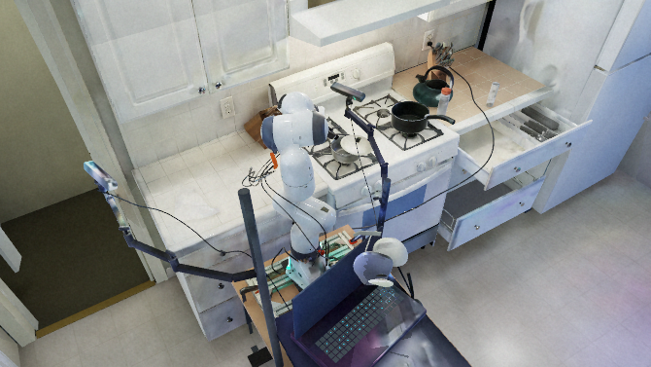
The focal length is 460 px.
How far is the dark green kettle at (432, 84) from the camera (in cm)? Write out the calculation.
Actual span: about 21.3 cm
Edges: (432, 66), (432, 106)
Span in pixels = 106 - 66 = 40 px
Distance = focal length * actual span / span in pixels = 460 * 21.3 / 40 = 244.9 cm
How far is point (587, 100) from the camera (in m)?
2.448
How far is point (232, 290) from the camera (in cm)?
231.9
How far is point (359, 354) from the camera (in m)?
1.434
